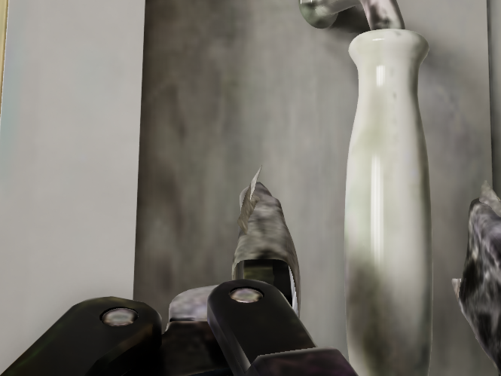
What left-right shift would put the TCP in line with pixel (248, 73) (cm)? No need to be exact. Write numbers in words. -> two centimetres to the left
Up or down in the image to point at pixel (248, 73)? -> up
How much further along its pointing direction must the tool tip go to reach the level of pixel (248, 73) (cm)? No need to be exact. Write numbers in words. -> four centimetres
